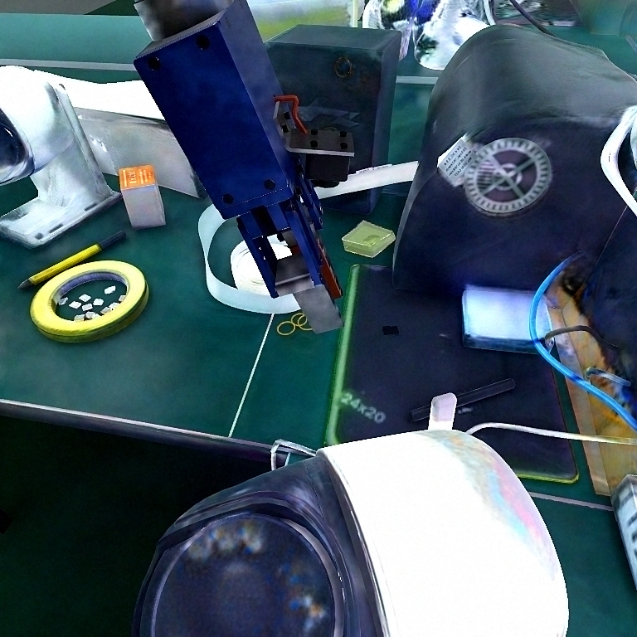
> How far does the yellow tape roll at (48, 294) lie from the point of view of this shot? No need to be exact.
around 51 cm
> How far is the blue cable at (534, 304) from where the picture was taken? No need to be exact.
around 40 cm
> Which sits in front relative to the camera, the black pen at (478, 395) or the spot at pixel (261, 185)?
the spot at pixel (261, 185)
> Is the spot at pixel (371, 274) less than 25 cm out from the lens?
no
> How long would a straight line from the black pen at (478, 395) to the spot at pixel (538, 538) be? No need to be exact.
around 24 cm
